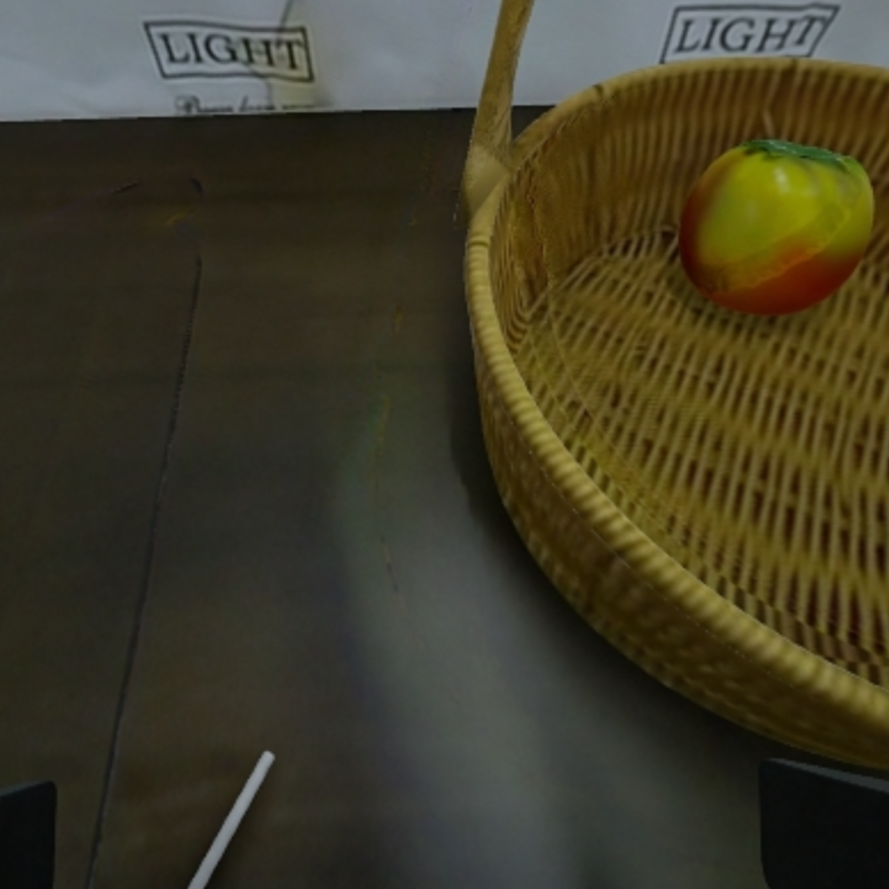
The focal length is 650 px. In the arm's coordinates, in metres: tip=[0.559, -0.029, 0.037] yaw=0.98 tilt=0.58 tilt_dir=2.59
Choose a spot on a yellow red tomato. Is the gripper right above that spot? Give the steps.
Yellow red tomato: pixel (759, 214)
Where the gripper would land: (424, 836)
Offset right in the picture ≈ 0.125 m
Offset up in the picture ≈ 0.185 m
Picture right, in the arm's axes = (cos(yaw), sin(yaw)) = (cos(0.98), sin(0.98)) = (0.557, 0.830)
Picture up, in the arm's axes = (-sin(yaw), cos(yaw)) = (-0.830, 0.557)
Move = offset right * picture right + offset up * picture up = 0.125 * (0.557, 0.830) + 0.185 * (-0.830, 0.557) = (-0.084, 0.207) m
New position = tip + move = (0.559, -0.029) + (-0.084, 0.207) = (0.475, 0.178) m
Length of the move = sqrt((-0.084)^2 + 0.207^2) = 0.223 m
Lined up (within 0.02 m)? 0.223 >= 0.02, so no
